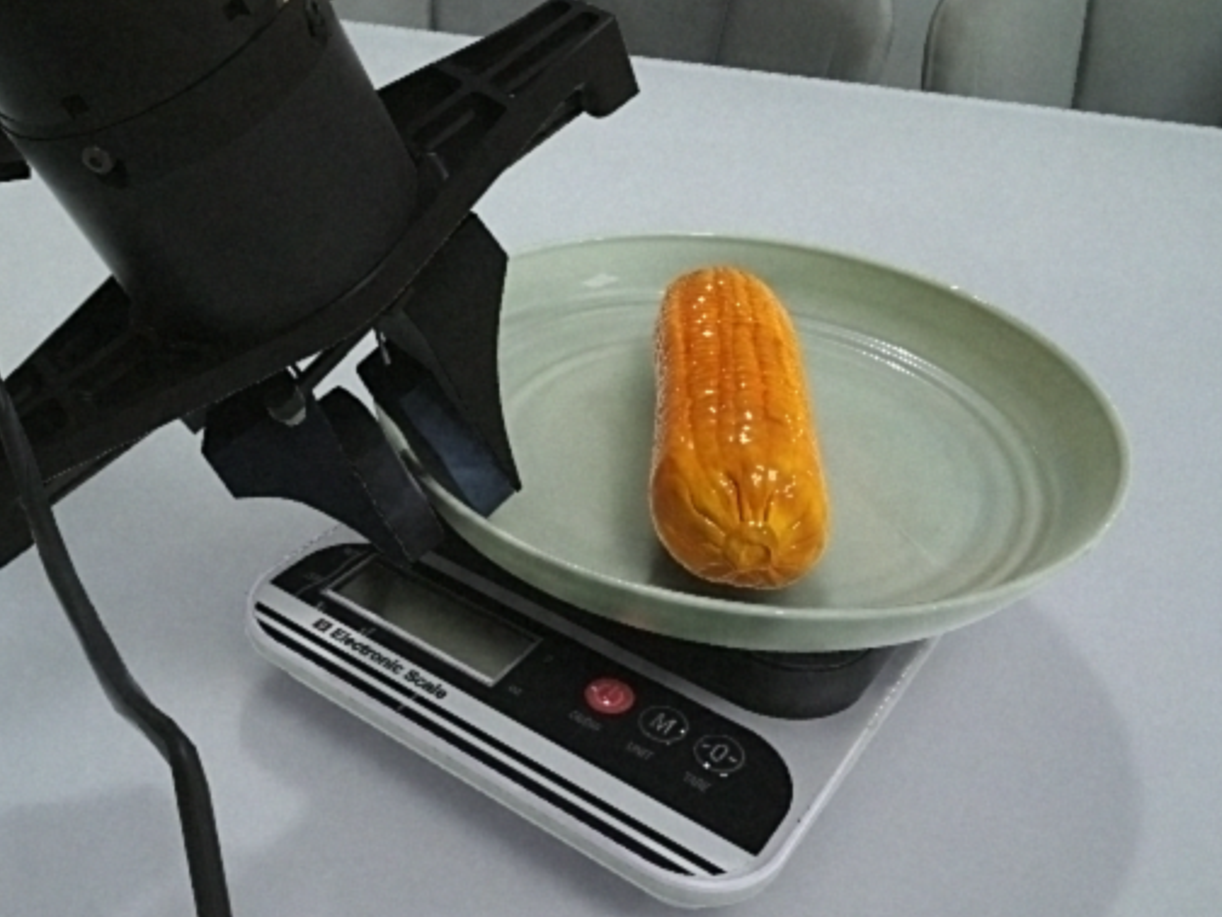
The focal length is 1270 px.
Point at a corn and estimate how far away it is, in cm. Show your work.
Pixel: (706, 350)
Edge pixels: (655, 428), (811, 428)
Size in the image = 811 − 655 = 156 px
Real size ≈ 3.6 cm
Depth = focal length × real size ÷ size in the image = 1270 × 3.6 ÷ 156 = 29.3 cm
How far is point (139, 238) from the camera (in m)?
0.209
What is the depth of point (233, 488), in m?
0.241
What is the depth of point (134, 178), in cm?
19.9
